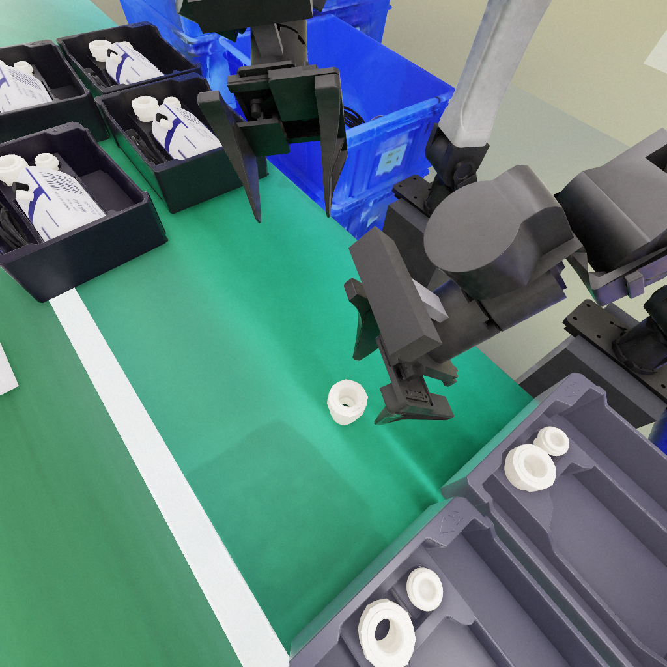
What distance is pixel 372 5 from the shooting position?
1072 mm

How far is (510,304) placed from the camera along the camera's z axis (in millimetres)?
255

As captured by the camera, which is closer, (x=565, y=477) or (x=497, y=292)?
(x=497, y=292)

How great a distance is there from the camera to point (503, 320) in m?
0.264

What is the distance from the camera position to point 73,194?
51.7cm

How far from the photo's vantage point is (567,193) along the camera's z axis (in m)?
0.244

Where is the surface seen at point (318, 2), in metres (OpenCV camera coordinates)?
(-0.014, -0.300, 0.325)

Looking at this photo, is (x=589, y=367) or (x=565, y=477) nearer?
(x=565, y=477)

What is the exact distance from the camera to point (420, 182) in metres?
0.697

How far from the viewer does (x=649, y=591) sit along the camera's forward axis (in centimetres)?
37.2

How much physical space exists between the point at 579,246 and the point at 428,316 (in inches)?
3.67

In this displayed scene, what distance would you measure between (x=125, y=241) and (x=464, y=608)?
60.4cm

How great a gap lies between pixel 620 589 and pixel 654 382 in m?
0.280

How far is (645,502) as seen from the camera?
0.418 m

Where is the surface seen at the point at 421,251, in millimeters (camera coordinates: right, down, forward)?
(163, -151, 663)

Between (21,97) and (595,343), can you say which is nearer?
(595,343)

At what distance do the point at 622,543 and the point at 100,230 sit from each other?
2.432 feet
